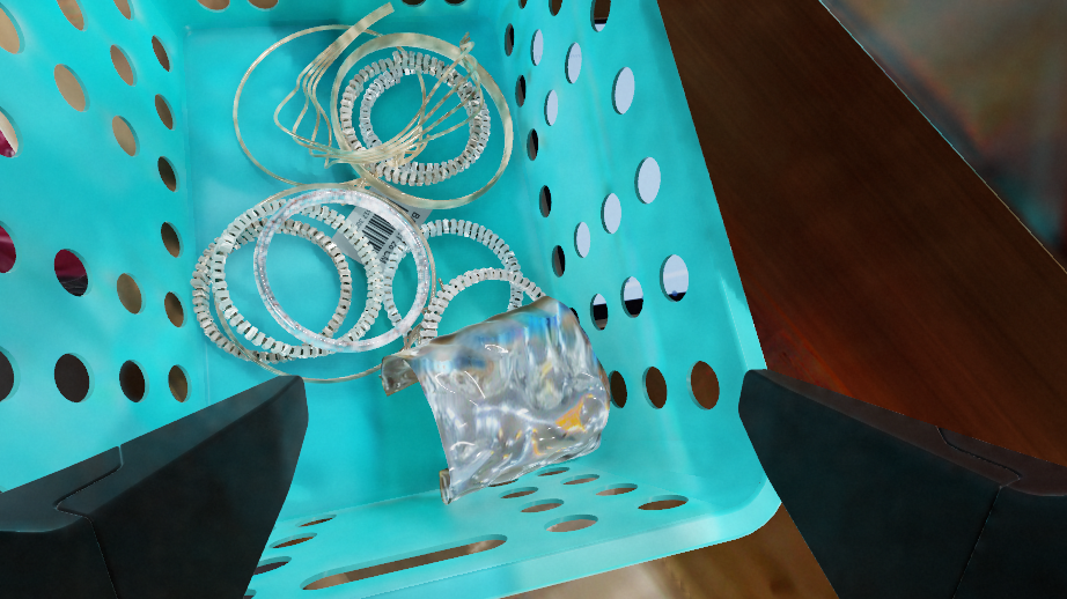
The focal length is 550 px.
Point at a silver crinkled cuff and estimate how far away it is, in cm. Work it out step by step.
Location: (545, 376)
Opposite edges: (473, 324), (530, 472)
Span in pixels = √((530 - 473)² + (472 - 324)²) = 159 px
Actual span ≈ 5.8 cm
Depth = focal length · actual span / span in pixels = 550 · 5.8 / 159 = 20.1 cm
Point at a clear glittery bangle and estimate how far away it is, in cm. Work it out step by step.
Location: (269, 297)
Opposite edges: (279, 208), (403, 333)
Span in pixels = √((403 - 279)² + (333 - 208)²) = 176 px
Actual span ≈ 6.8 cm
Depth = focal length · actual span / span in pixels = 550 · 6.8 / 176 = 21.2 cm
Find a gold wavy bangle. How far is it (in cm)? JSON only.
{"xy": [351, 35], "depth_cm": 27.5}
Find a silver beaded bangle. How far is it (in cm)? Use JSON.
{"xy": [266, 344], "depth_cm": 21.3}
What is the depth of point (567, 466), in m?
0.24
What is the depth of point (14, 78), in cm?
16.4
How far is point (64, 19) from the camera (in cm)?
19.1
